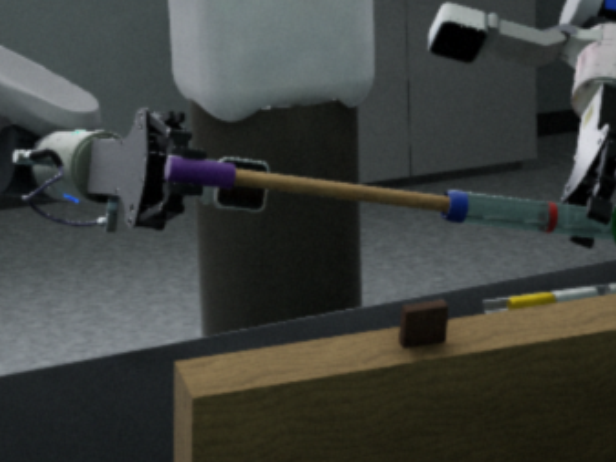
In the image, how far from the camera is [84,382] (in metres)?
1.301

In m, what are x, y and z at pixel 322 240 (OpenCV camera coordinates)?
(0.015, 0.009, 1.641)

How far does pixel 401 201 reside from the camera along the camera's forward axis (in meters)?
1.231

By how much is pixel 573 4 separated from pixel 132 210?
1.505 ft

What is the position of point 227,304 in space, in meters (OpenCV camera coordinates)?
(-0.081, 0.073, 1.666)

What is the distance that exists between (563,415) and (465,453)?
0.194 ft

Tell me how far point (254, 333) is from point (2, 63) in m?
0.310

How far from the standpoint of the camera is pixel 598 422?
0.905 metres

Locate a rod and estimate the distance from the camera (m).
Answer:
(178, 174), 1.174 m

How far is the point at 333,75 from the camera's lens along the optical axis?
1.603m

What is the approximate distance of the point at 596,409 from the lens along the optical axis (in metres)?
0.900

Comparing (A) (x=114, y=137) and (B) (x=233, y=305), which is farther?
(B) (x=233, y=305)

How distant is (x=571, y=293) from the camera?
4.225 ft

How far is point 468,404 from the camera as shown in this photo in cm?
86.7

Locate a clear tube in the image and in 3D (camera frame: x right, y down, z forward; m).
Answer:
(571, 220), at (0.203, -0.008, 1.268)

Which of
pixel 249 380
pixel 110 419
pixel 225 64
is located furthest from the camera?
pixel 225 64

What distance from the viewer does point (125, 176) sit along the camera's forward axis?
1244 mm

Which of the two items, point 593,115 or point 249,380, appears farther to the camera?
point 593,115

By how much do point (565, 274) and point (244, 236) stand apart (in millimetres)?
322
